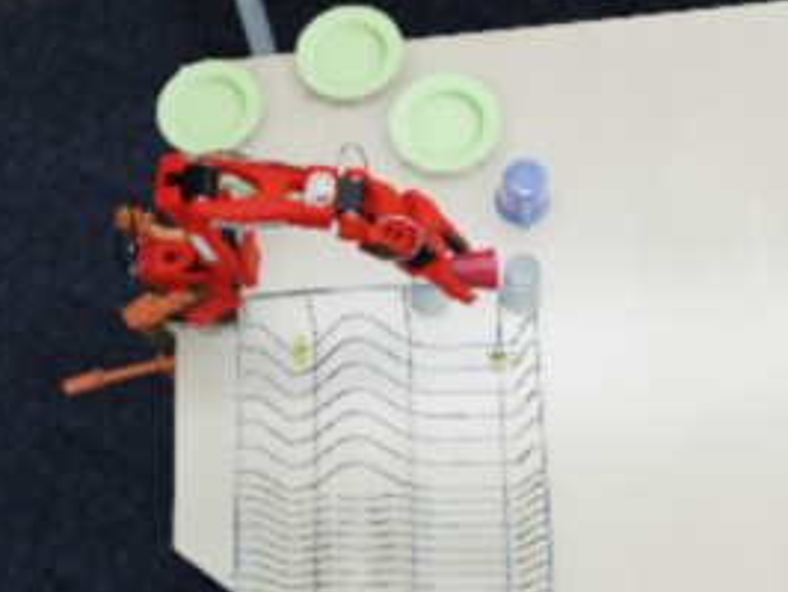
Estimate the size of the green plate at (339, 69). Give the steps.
Physical size ≈ 12.5 cm
Opposite edges: (296, 51), (402, 51)
Size in pixels = 402 - 296 = 106 px
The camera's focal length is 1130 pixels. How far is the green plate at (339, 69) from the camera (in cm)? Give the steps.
Depth = focal length * physical size / size in pixels = 1130 * 12.5 / 106 = 133.3 cm
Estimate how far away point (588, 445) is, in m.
1.164
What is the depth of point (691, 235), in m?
1.215
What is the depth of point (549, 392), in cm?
118.8
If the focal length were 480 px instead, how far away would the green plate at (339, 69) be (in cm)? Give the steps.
Depth = focal length * physical size / size in pixels = 480 * 12.5 / 106 = 56.6 cm
